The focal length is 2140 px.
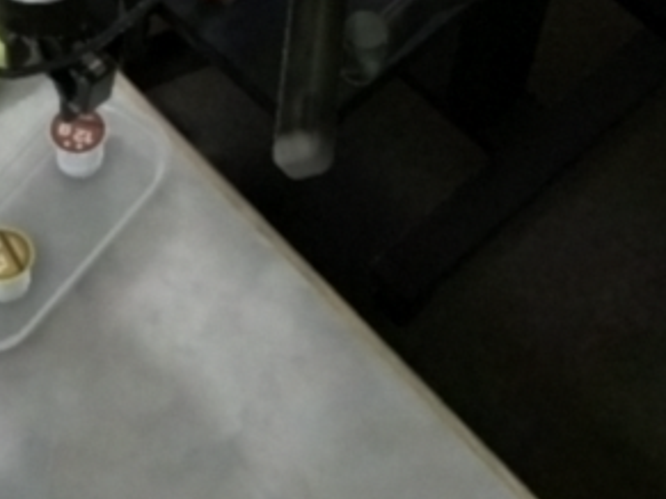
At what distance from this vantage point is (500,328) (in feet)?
8.402

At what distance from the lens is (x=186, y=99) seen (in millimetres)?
2681

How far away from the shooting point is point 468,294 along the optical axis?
2.580 m

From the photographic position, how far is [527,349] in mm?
2550

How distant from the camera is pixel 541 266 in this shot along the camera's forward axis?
2.604 meters

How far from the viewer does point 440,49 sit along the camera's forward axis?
2609 mm

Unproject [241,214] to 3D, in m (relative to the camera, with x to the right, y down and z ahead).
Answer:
(-0.074, -0.029, 1.746)

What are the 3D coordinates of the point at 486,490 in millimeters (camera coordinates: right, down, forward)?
(118, 186, 1646)

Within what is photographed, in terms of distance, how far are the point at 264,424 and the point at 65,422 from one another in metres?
0.154

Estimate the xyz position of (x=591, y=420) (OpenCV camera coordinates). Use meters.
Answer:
(0.303, 0.200, 2.513)

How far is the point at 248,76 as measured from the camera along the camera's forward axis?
1.832m

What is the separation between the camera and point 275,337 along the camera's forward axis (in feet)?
5.563

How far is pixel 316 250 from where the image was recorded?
2593mm
